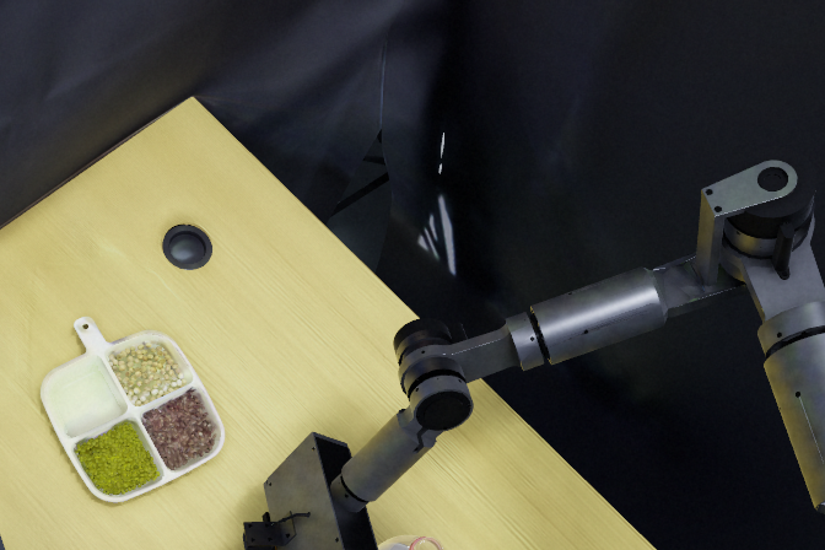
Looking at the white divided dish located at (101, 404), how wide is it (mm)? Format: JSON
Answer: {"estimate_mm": 167}
